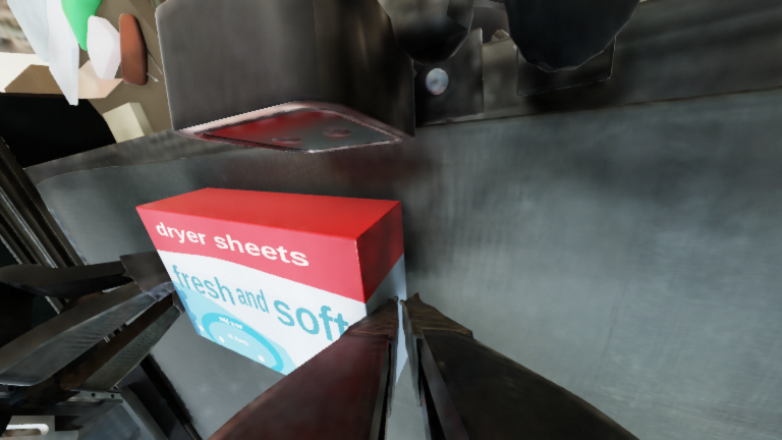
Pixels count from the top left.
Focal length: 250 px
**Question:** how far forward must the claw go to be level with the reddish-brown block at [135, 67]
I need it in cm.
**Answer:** 24.0 cm

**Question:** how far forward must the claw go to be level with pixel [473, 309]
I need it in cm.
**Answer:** 0.7 cm

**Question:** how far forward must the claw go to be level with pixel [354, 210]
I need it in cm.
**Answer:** 0.6 cm

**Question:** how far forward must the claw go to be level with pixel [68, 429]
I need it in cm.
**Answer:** 2.2 cm

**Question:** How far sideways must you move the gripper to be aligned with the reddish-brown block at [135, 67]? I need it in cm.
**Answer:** left: 29.1 cm

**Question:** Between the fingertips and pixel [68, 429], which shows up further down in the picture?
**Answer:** pixel [68, 429]

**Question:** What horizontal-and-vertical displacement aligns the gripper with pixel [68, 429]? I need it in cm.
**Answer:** left: 19.7 cm, down: 10.5 cm

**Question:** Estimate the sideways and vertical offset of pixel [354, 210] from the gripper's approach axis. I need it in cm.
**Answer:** left: 1.6 cm, up: 3.7 cm

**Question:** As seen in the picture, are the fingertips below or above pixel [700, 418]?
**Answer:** above

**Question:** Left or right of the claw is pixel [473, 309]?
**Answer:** right

